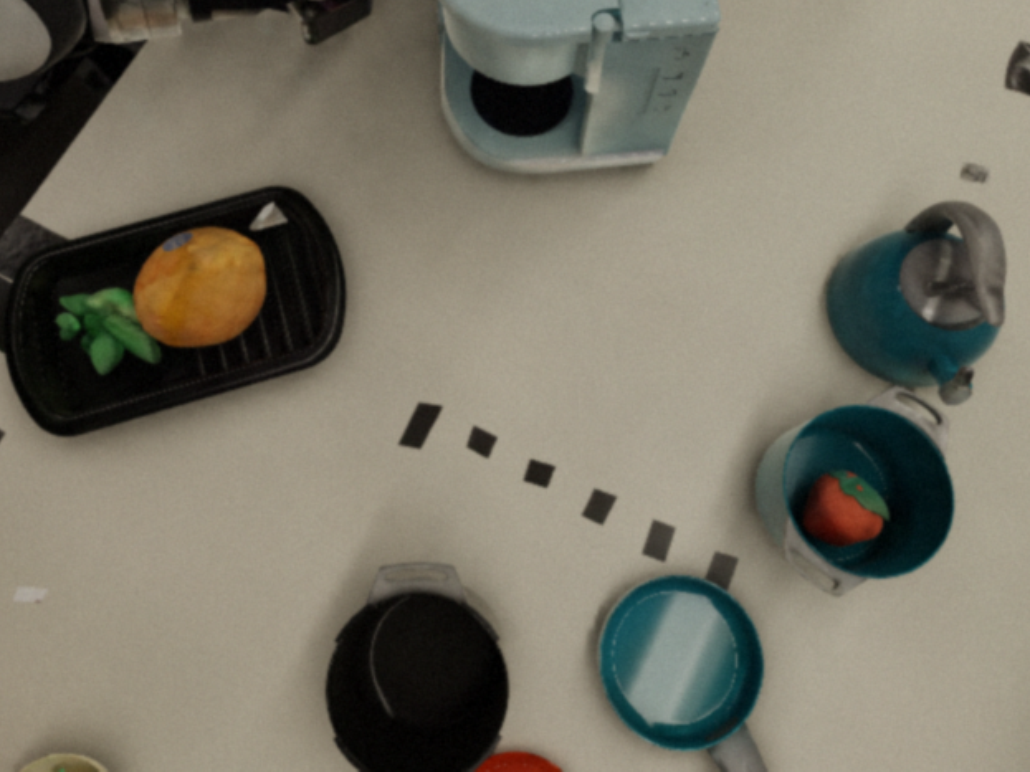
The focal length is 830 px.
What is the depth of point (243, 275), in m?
0.604
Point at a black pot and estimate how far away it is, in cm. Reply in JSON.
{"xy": [394, 652], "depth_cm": 58.7}
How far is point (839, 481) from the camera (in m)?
0.584
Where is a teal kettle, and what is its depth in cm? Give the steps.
Pixel: (880, 341)
Endpoints: (880, 379), (960, 201)
Span in the image = √((960 - 880)² + (379 - 201)²) = 195 px
Actual span ≈ 14.8 cm
Depth = focal length · actual span / span in the image = 830 · 14.8 / 195 = 63.0 cm
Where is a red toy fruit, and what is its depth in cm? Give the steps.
Pixel: (848, 503)
Endpoints: (830, 544), (862, 479)
Span in the image = √((862 - 830)² + (544 - 479)²) = 72 px
Actual span ≈ 5.1 cm
Depth = focal length · actual span / span in the image = 830 · 5.1 / 72 = 58.8 cm
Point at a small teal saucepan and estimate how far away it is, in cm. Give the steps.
Pixel: (673, 647)
Endpoints: (600, 677), (763, 672)
Span in the image = √((763 - 600)² + (677 - 672)²) = 163 px
Actual span ≈ 11.2 cm
Depth = focal length · actual span / span in the image = 830 · 11.2 / 163 = 57.0 cm
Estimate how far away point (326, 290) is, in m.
0.642
